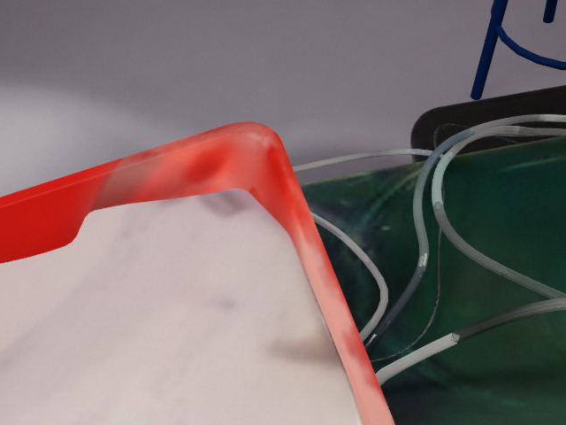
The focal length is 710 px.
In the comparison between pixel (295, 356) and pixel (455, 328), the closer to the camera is pixel (295, 356).
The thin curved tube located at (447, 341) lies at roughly 12.9 inches from the camera.
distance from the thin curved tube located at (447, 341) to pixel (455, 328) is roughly 2.3 inches
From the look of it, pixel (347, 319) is 11.3 inches from the camera.
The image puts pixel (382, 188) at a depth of 17.8 inches.
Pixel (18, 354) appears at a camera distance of 11.7 inches.
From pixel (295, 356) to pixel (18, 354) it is 4.6 inches.
